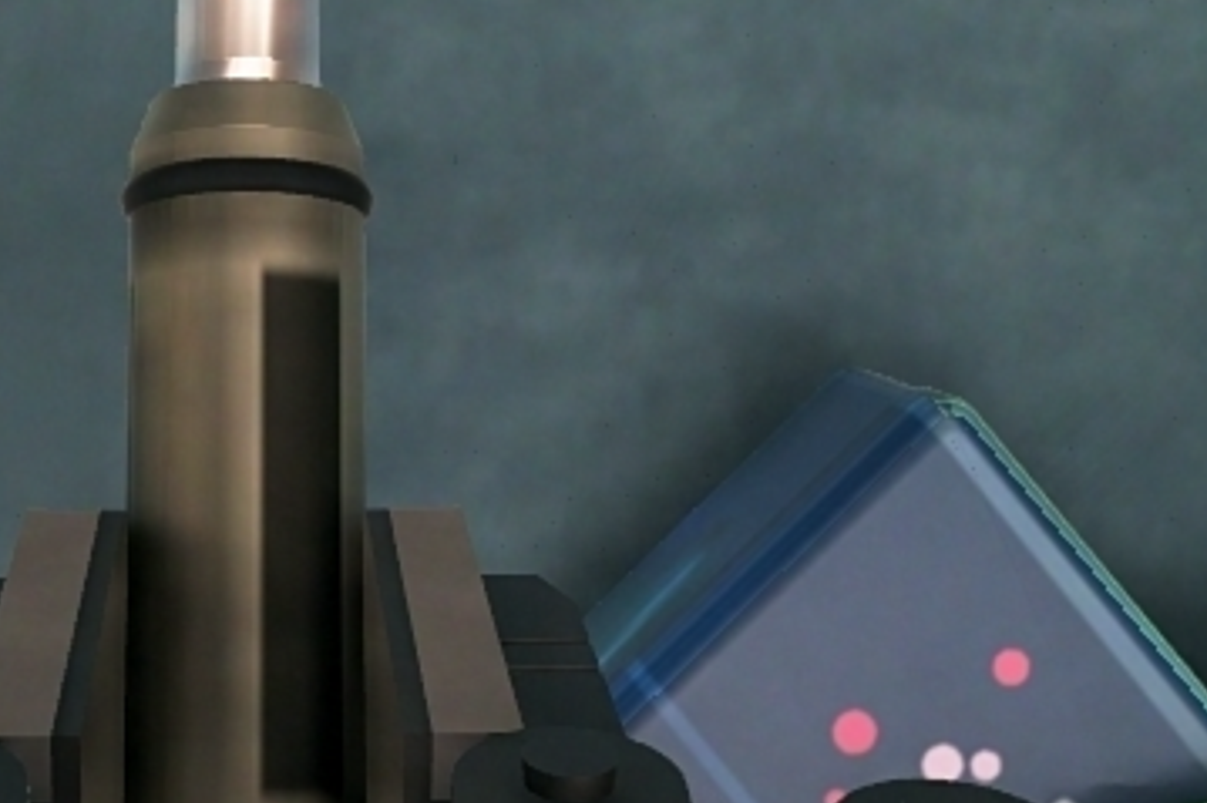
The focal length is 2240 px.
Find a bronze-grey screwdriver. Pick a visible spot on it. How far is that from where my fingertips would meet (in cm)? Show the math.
Where the fingertips would meet: at (245, 679), depth ≈ 15.3 cm
Bronze-grey screwdriver: at (280, 320), depth ≈ 15.5 cm
Forward = object depth - fingertip depth = 15.5 - 15.3 = 0.2 cm
Right of the fingertips ≈ 0.2 cm
Down from the fingertips ≈ -2.4 cm
Straight-line distance = √(forward² + right² + down²) = √(0.2² + 0.2² + (-2.4)²) = 2.4 cm
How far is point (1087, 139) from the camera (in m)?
0.264
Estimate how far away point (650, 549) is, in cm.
26.4
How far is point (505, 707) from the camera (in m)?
0.125
